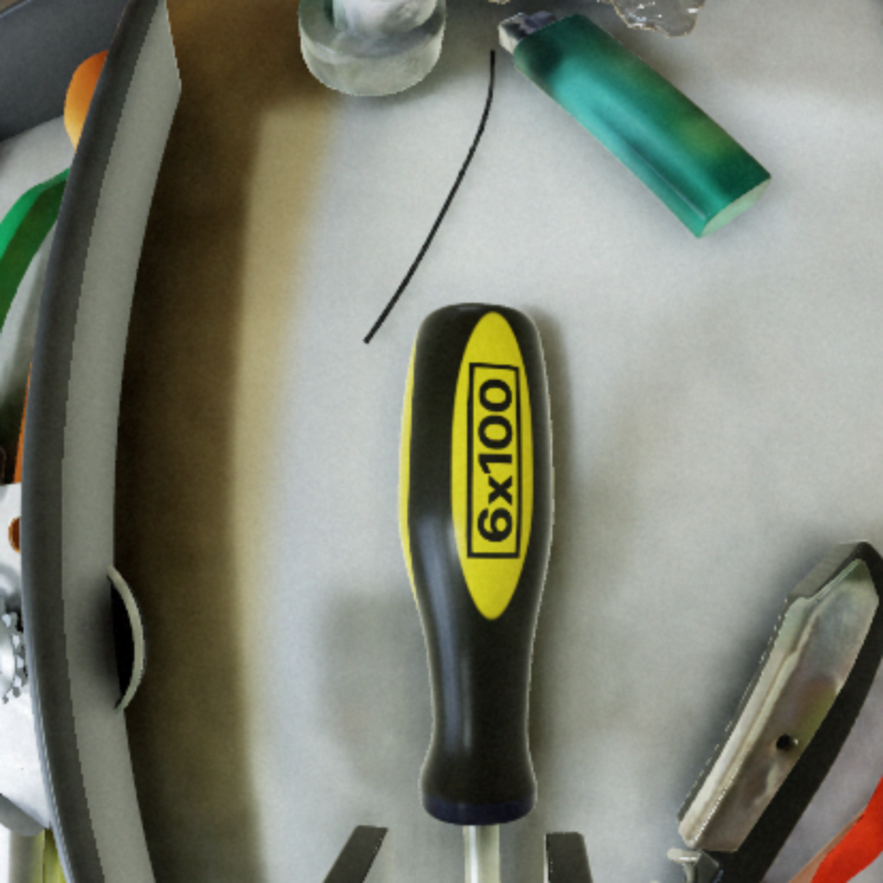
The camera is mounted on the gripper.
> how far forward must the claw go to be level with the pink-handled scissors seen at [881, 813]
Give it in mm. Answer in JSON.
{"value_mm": 7}
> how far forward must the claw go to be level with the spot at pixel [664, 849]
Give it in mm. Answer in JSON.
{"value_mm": 20}
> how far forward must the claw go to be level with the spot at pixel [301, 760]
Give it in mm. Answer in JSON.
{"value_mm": 23}
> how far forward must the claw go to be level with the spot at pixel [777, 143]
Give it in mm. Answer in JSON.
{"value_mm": 29}
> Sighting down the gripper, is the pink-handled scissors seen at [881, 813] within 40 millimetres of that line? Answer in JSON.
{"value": false}
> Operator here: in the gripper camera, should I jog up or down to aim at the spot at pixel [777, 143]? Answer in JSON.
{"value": "up"}
